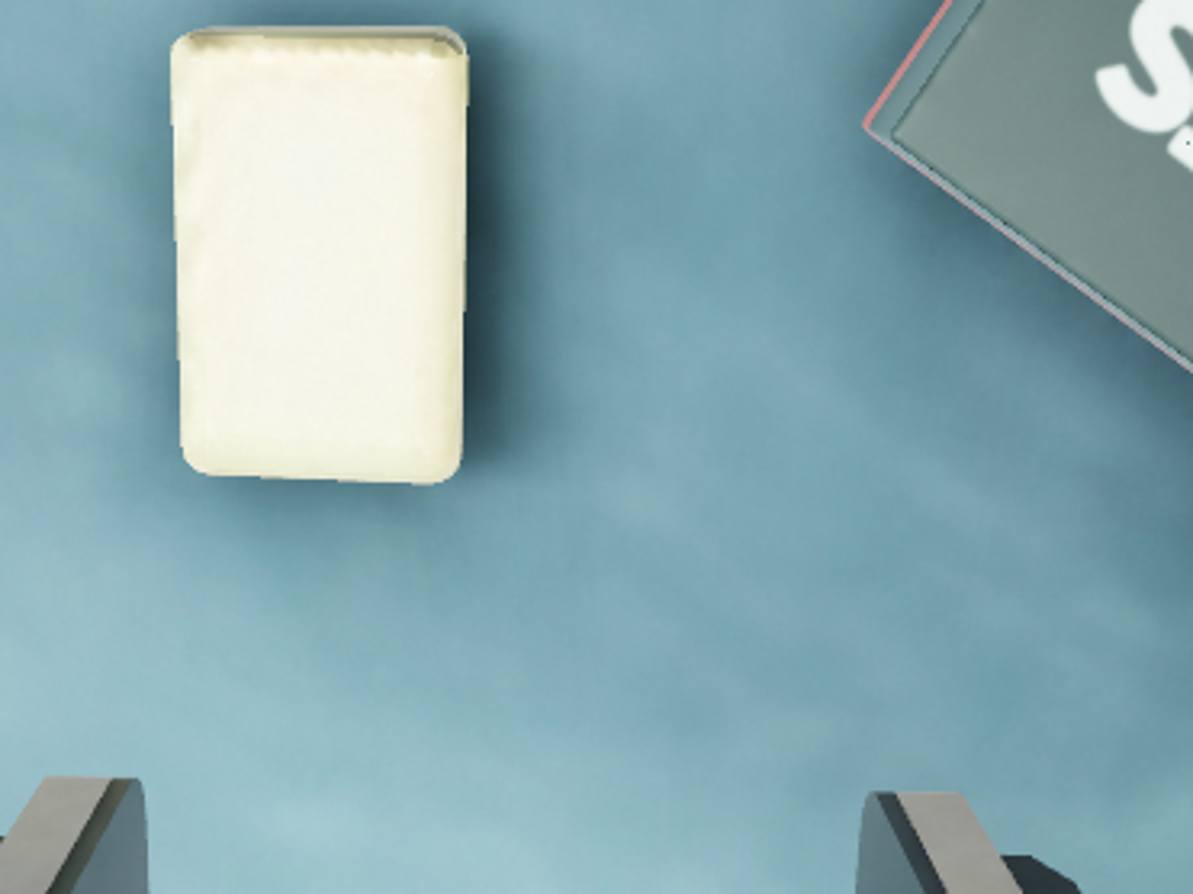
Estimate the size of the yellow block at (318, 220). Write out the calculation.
True size ≈ 4.0 cm
Opposite edges: (318, 25), (318, 479)
Size in the image = 479 - 25 = 454 px
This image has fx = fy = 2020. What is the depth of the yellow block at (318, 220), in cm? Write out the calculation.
Distance from the camera = focal length · true size / size in the image = 2020 · 4.0 / 454 = 17.8 cm
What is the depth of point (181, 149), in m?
0.178
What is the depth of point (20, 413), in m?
0.202
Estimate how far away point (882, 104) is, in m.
0.188
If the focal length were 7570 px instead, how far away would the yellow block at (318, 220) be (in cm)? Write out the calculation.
Distance from the camera = focal length · true size / size in the image = 7570 · 4.0 / 454 = 66.7 cm
